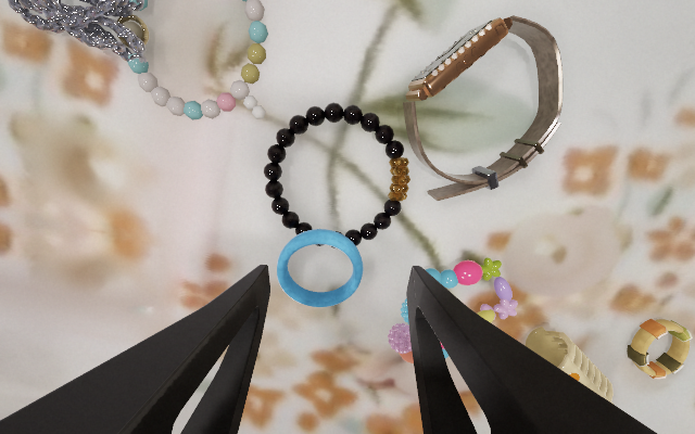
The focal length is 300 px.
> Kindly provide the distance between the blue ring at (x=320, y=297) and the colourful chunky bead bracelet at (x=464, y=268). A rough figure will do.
7 centimetres
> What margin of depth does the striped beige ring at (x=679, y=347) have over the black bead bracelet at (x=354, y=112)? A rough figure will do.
4 centimetres
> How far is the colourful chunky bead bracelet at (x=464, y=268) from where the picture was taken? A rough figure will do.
14 centimetres
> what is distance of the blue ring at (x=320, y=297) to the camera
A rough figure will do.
14 centimetres
